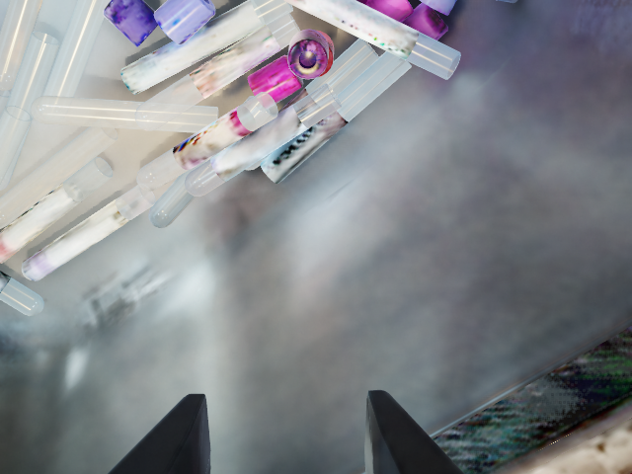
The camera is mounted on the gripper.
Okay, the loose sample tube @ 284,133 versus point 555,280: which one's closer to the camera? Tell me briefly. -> Point 555,280, I think.
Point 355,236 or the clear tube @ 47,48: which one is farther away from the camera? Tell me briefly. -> The clear tube @ 47,48 lies farther out.
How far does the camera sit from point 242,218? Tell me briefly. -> Estimated at 13.0 inches.
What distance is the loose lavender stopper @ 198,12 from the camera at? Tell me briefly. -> Roughly 10.8 inches from the viewpoint.
